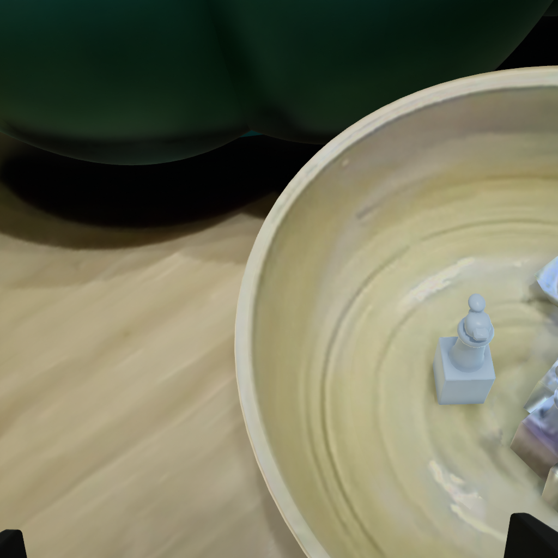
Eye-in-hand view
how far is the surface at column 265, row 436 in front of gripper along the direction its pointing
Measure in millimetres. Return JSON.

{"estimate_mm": 89}

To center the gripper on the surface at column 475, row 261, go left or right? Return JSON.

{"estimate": "right"}

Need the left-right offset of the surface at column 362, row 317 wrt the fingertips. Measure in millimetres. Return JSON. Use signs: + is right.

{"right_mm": 49}

